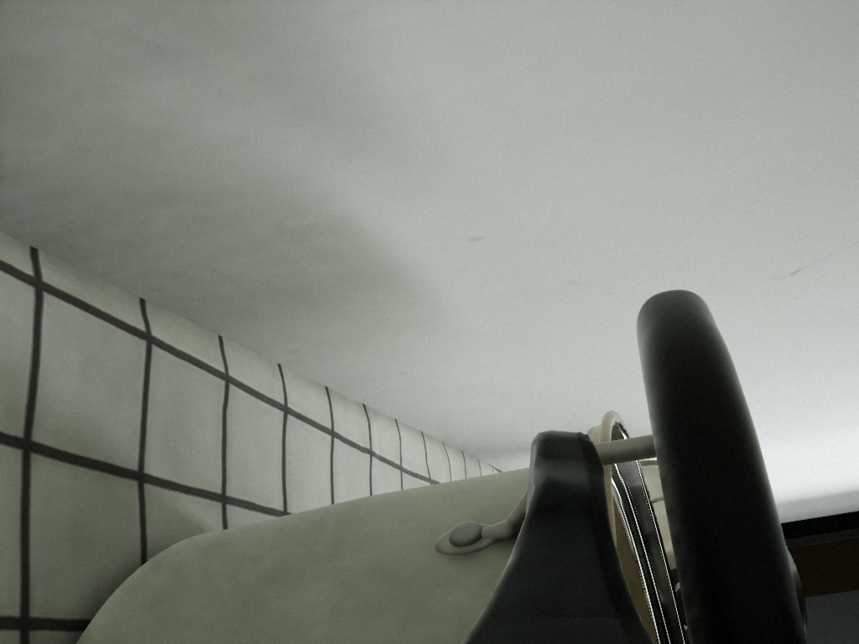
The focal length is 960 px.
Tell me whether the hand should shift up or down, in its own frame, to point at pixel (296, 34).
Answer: Up.
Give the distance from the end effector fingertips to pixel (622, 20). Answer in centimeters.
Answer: 9.8cm.
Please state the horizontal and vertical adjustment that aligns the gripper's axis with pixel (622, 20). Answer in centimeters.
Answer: Left by 0.8cm, then up by 4.6cm.
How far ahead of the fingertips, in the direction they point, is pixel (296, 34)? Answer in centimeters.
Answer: 7.4cm.
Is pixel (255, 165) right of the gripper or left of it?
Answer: Left.
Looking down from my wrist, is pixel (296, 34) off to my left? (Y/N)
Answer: Y.
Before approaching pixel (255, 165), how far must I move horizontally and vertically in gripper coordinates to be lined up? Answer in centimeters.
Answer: Left by 8.2cm, then up by 1.2cm.
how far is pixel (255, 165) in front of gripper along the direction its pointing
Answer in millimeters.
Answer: 107mm.
